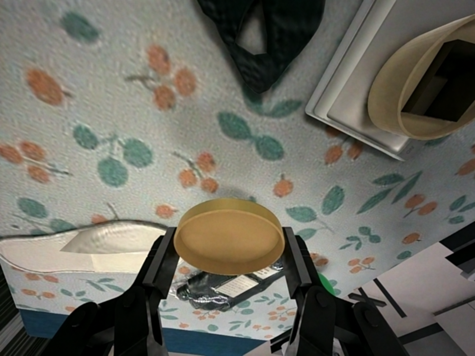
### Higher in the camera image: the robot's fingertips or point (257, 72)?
Point (257, 72).

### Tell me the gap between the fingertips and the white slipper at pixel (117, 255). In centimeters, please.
About 21.5 centimeters.

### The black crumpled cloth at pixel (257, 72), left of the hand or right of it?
Right.

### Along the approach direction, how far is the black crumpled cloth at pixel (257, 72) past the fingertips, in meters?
About 0.058 meters.

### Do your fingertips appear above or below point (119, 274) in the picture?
Above.

